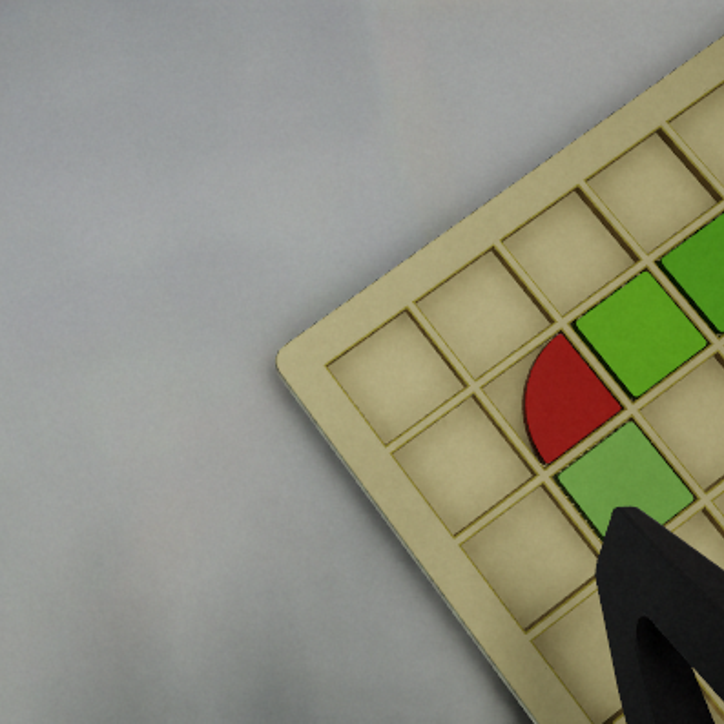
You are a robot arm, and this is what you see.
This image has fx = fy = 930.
(1) Judging by the image, how wide do you think the green tile seen at 630,336 is in mm?
Solution: 25
(2) I'm about to grab the red quarter circle tile seen at 580,396. How wide is it in mm?
Solution: 23
(3) Give me the depth of the red quarter circle tile seen at 580,396. Answer in mm.
Solution: 241
